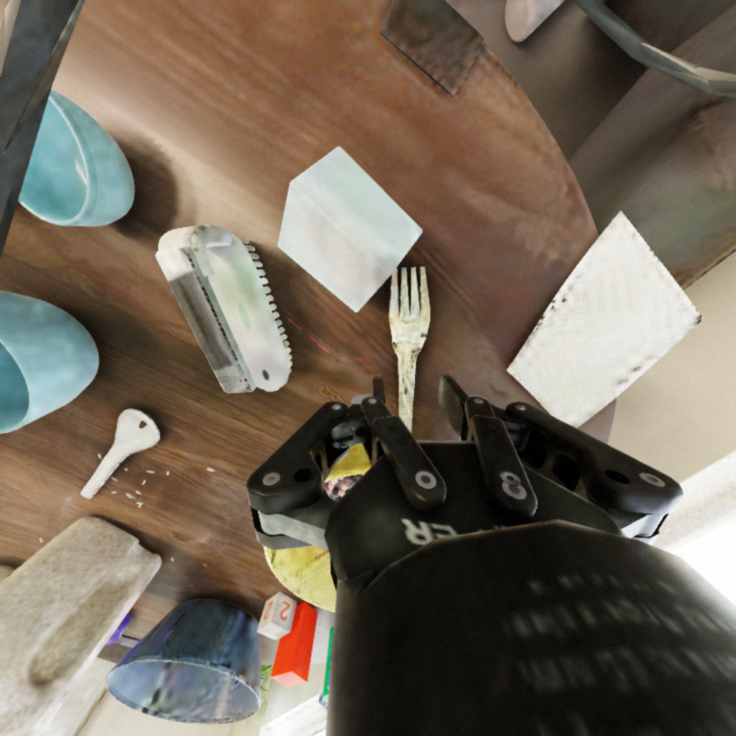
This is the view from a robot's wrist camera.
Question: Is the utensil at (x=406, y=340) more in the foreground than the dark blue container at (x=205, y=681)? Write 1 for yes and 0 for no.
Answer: 1

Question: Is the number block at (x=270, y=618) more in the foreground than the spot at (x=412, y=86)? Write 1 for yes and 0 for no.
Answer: 0

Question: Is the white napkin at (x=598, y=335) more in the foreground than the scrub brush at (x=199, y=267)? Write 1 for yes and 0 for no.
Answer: 0

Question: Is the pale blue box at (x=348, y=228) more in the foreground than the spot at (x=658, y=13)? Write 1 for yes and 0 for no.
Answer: 1

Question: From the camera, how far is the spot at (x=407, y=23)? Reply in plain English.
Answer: Along the camera's viewing axis, the spot at (x=407, y=23) is 12.5 cm out.

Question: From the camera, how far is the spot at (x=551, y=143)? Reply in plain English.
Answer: The range from the camera to the spot at (x=551, y=143) is 14.3 cm.

